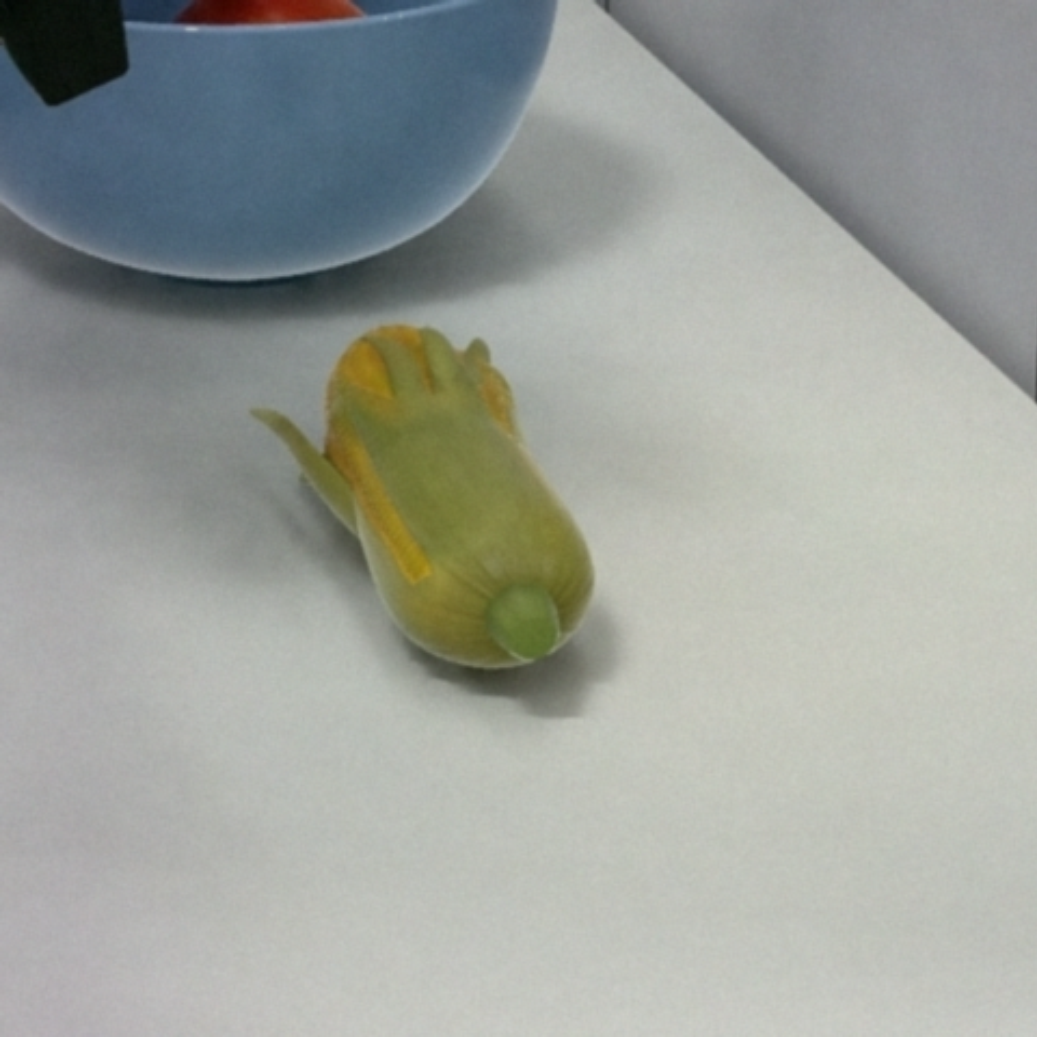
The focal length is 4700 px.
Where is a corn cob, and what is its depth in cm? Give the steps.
Location: (411, 405)
Edge pixels: (365, 554), (528, 447)
Span in the image = √((528 - 365)² + (554 - 447)²) = 195 px
Real span ≈ 4.9 cm
Distance from the camera = focal length × real span / span in the image = 4700 × 4.9 / 195 = 118.1 cm
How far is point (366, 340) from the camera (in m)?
1.236
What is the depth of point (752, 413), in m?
1.314
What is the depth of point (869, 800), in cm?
108.9
